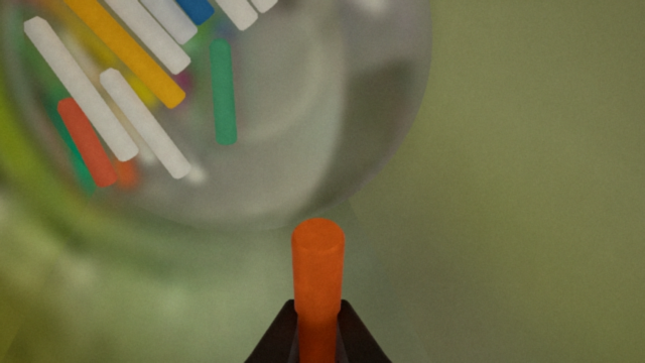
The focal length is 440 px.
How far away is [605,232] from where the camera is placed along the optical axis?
116 millimetres

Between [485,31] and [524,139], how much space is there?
0.041 meters

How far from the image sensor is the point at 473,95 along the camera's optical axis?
17.2 cm

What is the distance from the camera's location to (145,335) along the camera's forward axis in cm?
15.9

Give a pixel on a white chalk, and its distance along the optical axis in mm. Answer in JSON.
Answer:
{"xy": [174, 158], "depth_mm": 196}

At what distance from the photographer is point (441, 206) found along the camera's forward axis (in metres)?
0.180

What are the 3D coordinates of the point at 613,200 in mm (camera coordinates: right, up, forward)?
(75, -5, 115)

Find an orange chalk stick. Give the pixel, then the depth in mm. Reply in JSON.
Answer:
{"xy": [313, 287], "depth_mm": 93}

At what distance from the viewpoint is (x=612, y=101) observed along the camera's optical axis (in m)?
0.111

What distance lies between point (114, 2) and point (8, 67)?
0.147ft

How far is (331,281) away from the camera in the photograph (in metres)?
0.093

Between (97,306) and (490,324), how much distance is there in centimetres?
13.3

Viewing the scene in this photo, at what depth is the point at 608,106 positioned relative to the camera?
113 millimetres

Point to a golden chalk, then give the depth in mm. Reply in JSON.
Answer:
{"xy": [147, 67], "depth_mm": 176}

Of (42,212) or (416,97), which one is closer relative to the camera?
(42,212)

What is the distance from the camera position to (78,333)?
0.143 meters

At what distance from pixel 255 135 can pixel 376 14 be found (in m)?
0.076

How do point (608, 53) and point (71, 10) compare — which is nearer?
point (608, 53)

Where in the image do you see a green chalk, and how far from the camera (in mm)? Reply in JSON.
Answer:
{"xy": [222, 96], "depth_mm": 186}

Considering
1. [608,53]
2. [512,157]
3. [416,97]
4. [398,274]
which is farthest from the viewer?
[416,97]

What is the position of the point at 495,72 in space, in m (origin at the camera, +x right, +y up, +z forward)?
(0.061, 0.039, 0.157)
